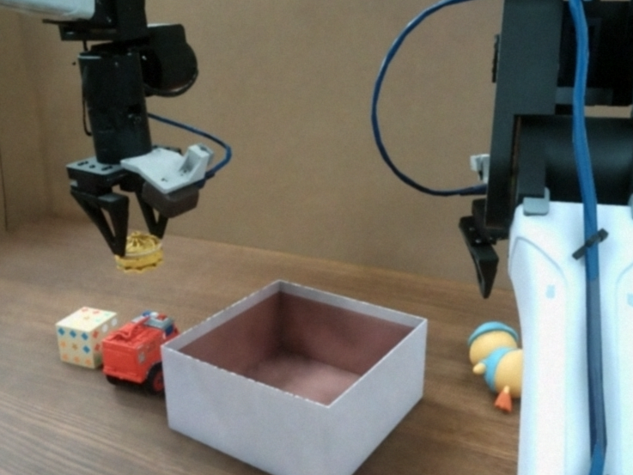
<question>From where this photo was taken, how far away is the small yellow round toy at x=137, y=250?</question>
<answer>700 mm or so.</answer>
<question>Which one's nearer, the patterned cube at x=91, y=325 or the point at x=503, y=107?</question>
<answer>The point at x=503, y=107, by the look of it.</answer>
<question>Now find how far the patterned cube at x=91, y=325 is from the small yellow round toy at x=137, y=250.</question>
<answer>They're about 121 mm apart.</answer>
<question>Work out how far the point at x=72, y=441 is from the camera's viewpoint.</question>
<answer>Roughly 632 mm.</answer>
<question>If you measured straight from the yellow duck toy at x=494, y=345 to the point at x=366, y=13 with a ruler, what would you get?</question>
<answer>Around 496 mm.</answer>
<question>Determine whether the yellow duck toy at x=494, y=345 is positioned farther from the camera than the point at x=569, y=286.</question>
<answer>Yep</answer>
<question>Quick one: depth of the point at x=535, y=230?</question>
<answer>Roughly 301 mm from the viewpoint.</answer>
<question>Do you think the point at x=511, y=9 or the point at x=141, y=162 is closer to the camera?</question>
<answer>The point at x=511, y=9 is nearer.</answer>
